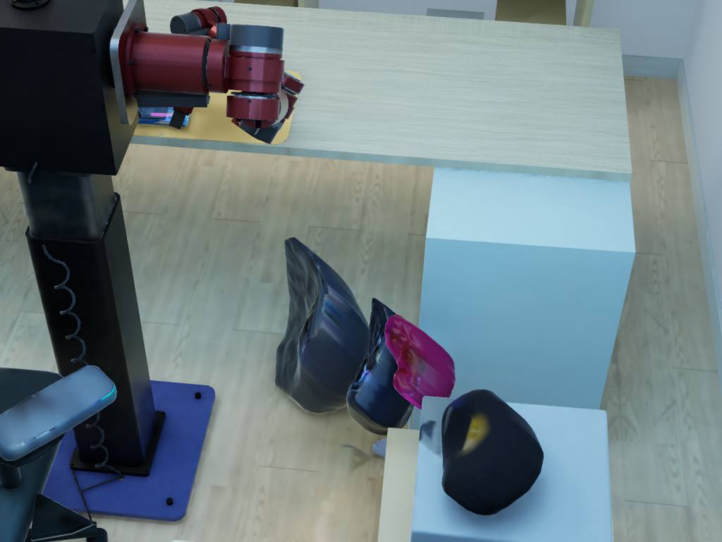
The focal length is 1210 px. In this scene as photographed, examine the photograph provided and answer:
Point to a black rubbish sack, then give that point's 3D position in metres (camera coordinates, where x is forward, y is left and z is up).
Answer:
[316, 293], at (2.983, 0.109, -0.057)

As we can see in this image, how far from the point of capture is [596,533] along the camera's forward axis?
7.389 ft

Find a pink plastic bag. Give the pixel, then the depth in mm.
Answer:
(410, 354), 2568 mm

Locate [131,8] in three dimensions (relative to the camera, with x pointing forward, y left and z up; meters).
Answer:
(2.189, 0.417, 0.477)

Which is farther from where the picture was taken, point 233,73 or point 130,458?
point 130,458

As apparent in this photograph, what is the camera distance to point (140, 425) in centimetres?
290.8

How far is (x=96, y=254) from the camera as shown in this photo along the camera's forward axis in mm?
2476

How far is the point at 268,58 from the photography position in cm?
217.7

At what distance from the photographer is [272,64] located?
217.6 centimetres

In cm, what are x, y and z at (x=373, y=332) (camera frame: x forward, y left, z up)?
(276.6, -2.8, -14.0)

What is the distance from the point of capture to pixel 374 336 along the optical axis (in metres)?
2.74

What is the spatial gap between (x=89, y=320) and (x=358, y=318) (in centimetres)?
67.6

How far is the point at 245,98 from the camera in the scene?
2.18m

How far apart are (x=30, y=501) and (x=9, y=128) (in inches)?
29.31

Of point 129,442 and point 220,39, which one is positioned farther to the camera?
point 129,442

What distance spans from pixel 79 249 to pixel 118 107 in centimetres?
39.8

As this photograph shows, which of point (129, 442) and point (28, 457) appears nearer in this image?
point (28, 457)

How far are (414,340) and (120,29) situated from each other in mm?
909

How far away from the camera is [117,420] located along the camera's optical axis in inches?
112.09
